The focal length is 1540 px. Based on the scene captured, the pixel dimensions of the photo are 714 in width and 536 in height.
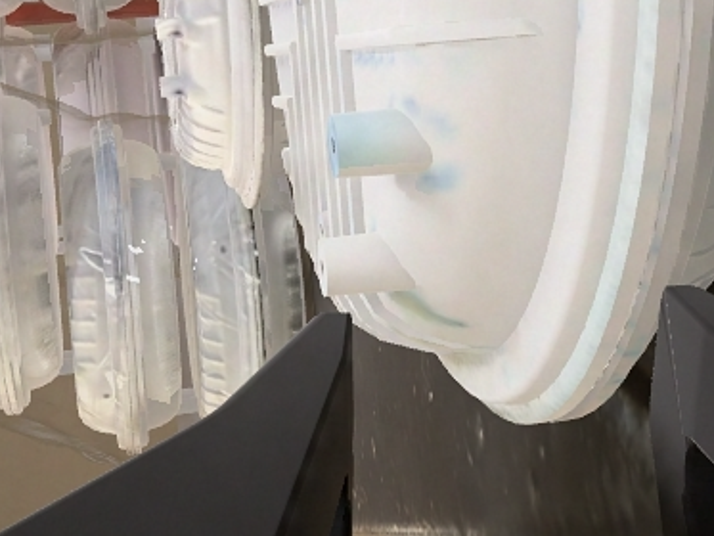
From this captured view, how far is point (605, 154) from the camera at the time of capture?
0.17 m

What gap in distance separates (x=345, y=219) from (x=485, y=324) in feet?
0.09

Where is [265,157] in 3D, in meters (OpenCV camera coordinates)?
(-0.036, -0.043, 0.601)

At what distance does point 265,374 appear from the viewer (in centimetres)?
10.7

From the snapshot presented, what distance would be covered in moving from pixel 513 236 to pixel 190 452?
4.23 inches

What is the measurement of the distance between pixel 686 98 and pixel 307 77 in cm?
9.5

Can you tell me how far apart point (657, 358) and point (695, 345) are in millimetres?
16

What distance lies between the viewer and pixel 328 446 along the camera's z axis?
0.324ft

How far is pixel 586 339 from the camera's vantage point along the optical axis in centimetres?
19.4

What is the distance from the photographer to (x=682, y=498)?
0.12m

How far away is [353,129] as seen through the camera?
183 millimetres

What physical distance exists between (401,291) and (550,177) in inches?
1.34

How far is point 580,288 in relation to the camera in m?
0.19

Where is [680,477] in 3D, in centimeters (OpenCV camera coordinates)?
(2.5, 1.6, 12.1)

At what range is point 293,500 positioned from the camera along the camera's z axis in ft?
0.26

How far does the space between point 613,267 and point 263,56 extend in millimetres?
403

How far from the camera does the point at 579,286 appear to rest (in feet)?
0.61

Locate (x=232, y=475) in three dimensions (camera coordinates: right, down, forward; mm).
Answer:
(-7, 11, 84)
